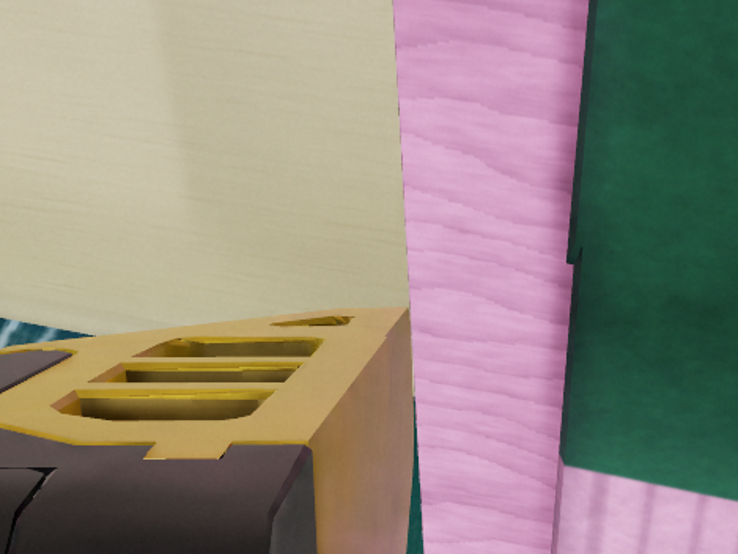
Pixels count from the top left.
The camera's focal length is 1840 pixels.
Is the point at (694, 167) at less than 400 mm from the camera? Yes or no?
yes

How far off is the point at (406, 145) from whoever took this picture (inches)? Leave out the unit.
8.5

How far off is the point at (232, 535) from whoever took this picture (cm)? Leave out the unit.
7.2

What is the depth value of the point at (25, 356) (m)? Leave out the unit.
0.119

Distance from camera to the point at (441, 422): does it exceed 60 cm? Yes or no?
no

